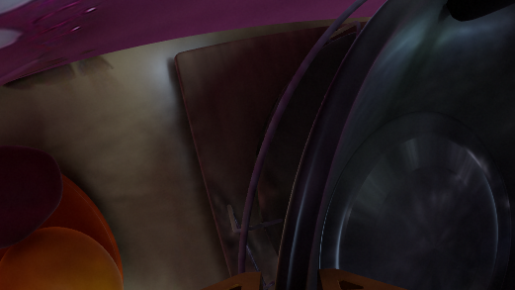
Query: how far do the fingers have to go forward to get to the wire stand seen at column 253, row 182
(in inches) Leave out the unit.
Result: 1.1
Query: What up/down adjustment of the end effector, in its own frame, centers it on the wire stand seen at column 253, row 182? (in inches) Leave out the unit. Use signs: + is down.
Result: -0.4
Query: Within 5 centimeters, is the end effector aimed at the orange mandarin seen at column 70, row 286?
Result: no
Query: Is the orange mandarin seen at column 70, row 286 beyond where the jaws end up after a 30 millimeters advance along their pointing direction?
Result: yes
